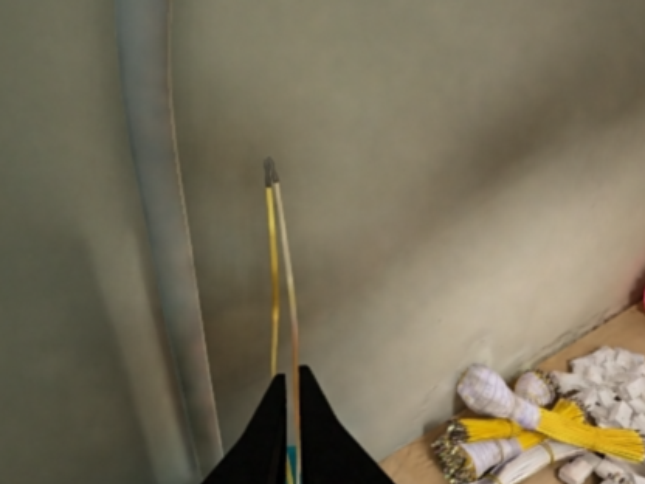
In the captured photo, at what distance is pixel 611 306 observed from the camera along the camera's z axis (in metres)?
0.502

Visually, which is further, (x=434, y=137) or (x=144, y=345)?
(x=434, y=137)

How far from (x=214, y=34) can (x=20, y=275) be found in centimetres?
10.3

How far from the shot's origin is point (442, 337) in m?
0.276

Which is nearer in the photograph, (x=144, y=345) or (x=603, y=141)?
(x=144, y=345)

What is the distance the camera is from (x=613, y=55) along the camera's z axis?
23.7 cm

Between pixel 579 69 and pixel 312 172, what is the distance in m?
0.206

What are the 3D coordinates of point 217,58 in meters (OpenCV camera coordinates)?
(-0.036, -0.063, 0.112)

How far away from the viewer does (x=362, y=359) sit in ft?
0.752

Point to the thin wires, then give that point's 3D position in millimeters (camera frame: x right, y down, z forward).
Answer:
(267, 163), at (-15, -22, 90)

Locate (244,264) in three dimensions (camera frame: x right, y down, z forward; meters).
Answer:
(-0.036, 0.010, 0.151)

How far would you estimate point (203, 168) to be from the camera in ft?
0.409

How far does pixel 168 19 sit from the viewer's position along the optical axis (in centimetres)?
7.6

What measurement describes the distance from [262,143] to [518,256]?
249 mm

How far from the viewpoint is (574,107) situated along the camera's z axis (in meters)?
0.239

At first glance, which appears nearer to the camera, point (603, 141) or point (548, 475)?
point (603, 141)

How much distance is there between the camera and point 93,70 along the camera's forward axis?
0.097m

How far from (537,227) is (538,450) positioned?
0.198 meters
